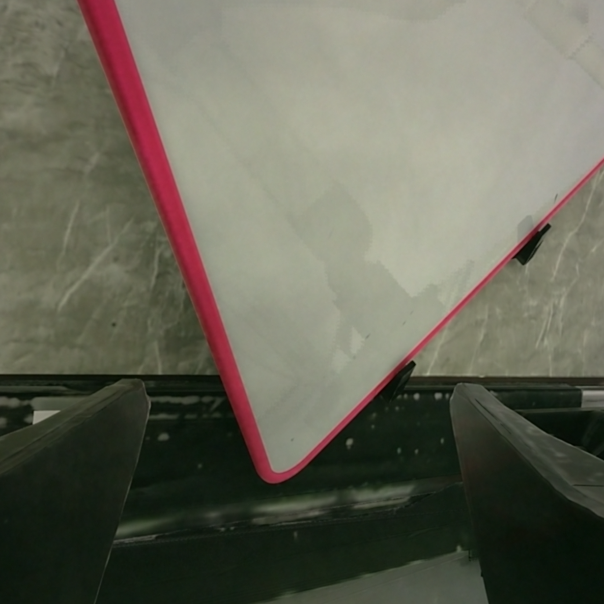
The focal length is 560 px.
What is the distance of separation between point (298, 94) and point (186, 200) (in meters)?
0.045

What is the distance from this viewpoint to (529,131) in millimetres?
294

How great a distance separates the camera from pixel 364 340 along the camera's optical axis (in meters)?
0.272

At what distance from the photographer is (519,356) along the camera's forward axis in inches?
17.00

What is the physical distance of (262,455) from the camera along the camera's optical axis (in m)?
0.251

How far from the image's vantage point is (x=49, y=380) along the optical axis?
0.265 metres

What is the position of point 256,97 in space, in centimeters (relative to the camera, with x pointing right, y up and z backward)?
(-1.2, 5.4, -14.8)

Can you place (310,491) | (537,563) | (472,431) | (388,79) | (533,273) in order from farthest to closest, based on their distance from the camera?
1. (533,273)
2. (310,491)
3. (388,79)
4. (472,431)
5. (537,563)

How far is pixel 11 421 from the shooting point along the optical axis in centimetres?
24.4

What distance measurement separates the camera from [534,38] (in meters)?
0.246

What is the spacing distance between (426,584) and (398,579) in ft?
0.094

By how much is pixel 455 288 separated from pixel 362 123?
167mm

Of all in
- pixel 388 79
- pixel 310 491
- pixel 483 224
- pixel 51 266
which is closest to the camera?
pixel 388 79

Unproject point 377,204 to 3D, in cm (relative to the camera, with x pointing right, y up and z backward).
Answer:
(2.9, 3.8, -21.9)

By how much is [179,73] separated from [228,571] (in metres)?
0.263

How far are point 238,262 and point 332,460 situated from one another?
0.199m

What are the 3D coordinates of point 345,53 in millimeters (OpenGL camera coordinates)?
(13, 73, -164)

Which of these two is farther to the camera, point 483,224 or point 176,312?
point 483,224

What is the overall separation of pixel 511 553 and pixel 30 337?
8.49 inches

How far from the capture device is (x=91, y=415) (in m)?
0.119

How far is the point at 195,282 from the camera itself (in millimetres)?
165

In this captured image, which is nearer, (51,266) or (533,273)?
(51,266)

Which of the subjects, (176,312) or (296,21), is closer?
(296,21)
